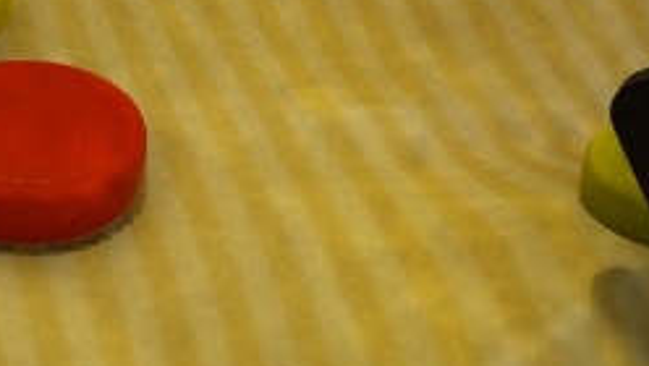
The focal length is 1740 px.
Q: what depth is the red circle at column 17, row 132 at
Report lengths in cm. Answer in a sentence.
A: The red circle at column 17, row 132 lies at roughly 23 cm from the camera.
Q: Tell me the distance between the camera and the spot at pixel column 637, row 247. Report lengths in cm. Answer in a sentence.
A: Along the camera's viewing axis, the spot at pixel column 637, row 247 is 22 cm out.
Q: What's the z-distance of the spot at pixel column 611, row 192 from the camera? Report lengths in cm. Answer in a sentence.
A: From where the picture was taken, the spot at pixel column 611, row 192 is about 22 cm away.
